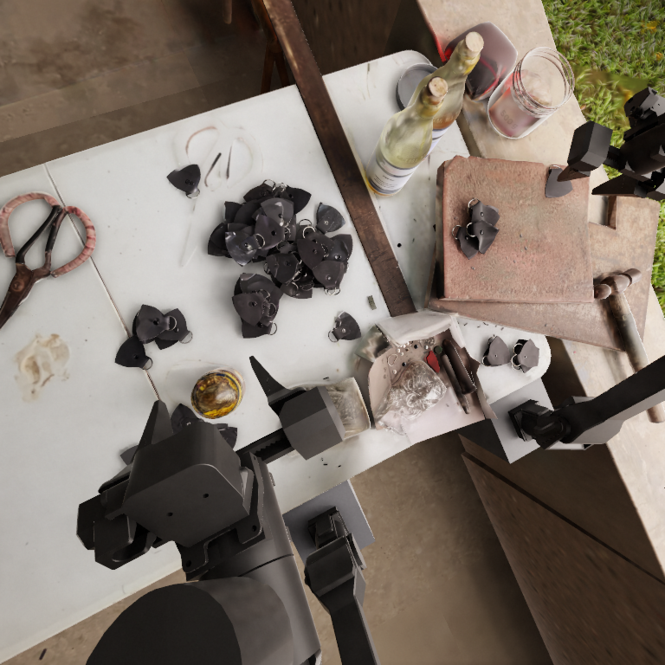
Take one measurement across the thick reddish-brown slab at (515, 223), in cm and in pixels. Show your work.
True size ≈ 26.7 cm
Opposite edges: (513, 301), (517, 161)
Size in the image = sqrt((517 - 513)^2 + (301 - 161)^2) = 140 px
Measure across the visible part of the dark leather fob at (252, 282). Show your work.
True size ≈ 5.9 cm
Opposite edges: (240, 282), (275, 284)
Size in the image = sqrt((275 - 240)^2 + (284 - 282)^2) = 35 px
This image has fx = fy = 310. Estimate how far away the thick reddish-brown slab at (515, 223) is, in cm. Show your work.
Distance from the camera = focal length * true size / size in the image = 310 * 26.7 / 140 = 59.1 cm
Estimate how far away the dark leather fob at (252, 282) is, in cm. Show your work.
Distance from the camera = focal length * true size / size in the image = 310 * 5.9 / 35 = 52.3 cm
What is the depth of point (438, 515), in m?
1.410
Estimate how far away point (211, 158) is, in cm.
56.1
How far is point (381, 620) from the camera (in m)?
1.346
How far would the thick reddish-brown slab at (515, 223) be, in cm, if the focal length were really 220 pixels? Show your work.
Distance from the camera = focal length * true size / size in the image = 220 * 26.7 / 140 = 42.0 cm
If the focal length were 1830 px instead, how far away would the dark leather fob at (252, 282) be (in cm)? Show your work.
Distance from the camera = focal length * true size / size in the image = 1830 * 5.9 / 35 = 308.5 cm
